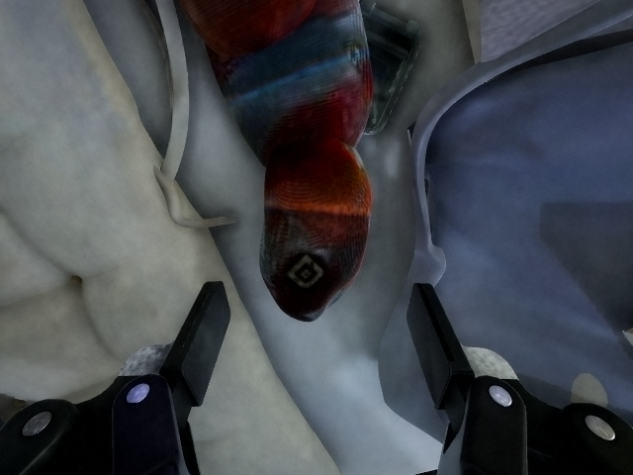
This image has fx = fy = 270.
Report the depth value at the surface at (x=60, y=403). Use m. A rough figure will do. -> 0.06 m.
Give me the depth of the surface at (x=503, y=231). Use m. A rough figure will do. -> 0.13 m.
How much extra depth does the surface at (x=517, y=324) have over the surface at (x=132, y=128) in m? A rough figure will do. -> 0.04 m.
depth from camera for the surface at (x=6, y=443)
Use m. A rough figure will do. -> 0.06 m.
